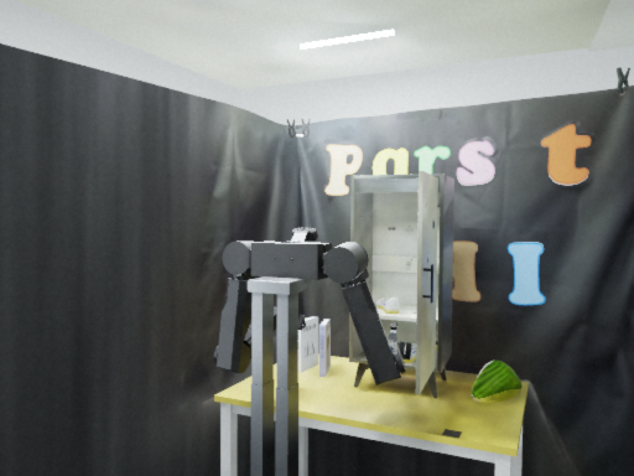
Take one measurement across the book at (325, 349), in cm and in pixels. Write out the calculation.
True span ~ 26.7 cm
Opposite edges: (325, 319), (325, 376)
Span in the image = 376 - 319 = 57 px
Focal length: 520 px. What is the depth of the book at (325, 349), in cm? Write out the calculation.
Depth = focal length * true span / span in the image = 520 * 26.7 / 57 = 243.6 cm
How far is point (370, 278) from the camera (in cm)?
254.7
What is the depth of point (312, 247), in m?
1.700
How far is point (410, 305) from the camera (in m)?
2.506
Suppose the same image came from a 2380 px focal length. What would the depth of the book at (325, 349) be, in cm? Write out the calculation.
Depth = focal length * true span / span in the image = 2380 * 26.7 / 57 = 1114.8 cm
